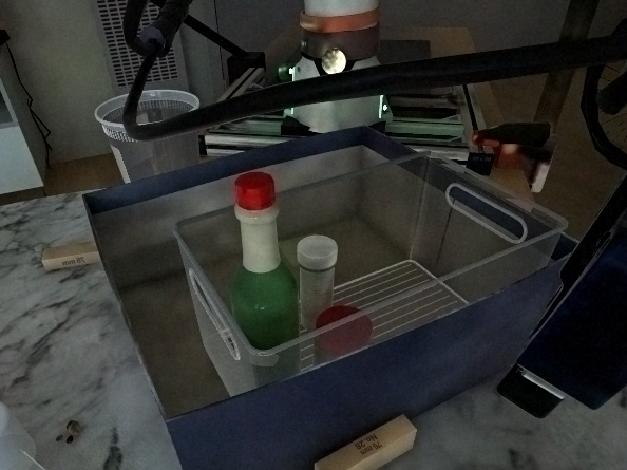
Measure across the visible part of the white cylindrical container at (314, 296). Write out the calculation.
True span: about 2.9 cm
Opposite edges: (300, 296), (333, 296)
Span in pixels = 333 - 300 = 33 px
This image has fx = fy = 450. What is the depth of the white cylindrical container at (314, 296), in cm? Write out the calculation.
Distance from the camera = focal length * true span / span in pixels = 450 * 2.9 / 33 = 39.5 cm
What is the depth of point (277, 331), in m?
0.32
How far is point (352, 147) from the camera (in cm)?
51.4
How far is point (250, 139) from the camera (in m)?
0.76
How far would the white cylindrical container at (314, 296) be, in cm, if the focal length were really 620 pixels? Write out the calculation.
Distance from the camera = focal length * true span / span in pixels = 620 * 2.9 / 33 = 54.5 cm
